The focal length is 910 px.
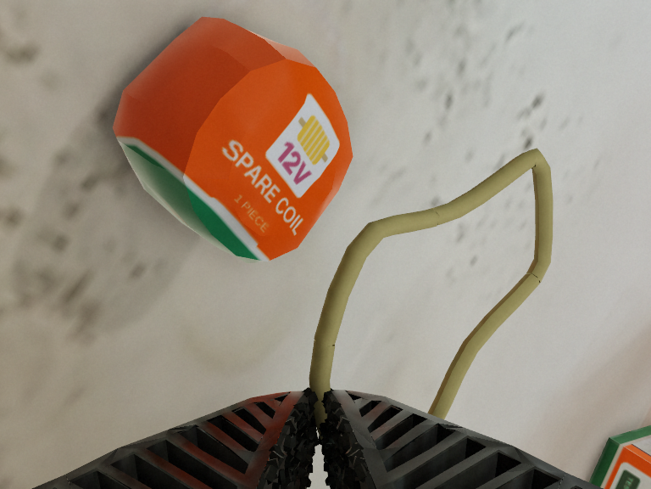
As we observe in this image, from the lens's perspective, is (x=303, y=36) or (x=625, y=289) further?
(x=625, y=289)

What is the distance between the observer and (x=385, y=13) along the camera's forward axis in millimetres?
177

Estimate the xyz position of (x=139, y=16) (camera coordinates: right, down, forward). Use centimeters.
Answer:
(-2.9, -3.5, 14.2)

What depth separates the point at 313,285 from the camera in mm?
197

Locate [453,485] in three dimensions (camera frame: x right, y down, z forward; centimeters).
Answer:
(1.0, 1.9, 7.2)

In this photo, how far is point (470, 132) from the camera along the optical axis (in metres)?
0.21

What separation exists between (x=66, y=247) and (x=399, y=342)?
0.10 m

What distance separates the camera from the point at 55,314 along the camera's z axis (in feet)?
0.51

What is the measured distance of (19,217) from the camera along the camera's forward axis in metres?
0.14

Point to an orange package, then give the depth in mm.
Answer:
(273,153), 134 mm

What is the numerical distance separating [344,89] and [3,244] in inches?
2.82

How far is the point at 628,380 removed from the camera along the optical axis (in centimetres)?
34.5

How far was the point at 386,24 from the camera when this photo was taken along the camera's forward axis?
179 millimetres

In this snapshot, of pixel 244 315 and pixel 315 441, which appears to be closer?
pixel 315 441

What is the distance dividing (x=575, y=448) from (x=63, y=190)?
0.25 m

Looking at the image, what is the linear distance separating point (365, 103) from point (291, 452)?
0.366 feet

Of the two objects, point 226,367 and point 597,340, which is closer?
point 226,367

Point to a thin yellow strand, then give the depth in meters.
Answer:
(342, 278), 0.089 meters

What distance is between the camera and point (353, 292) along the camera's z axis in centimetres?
20.7
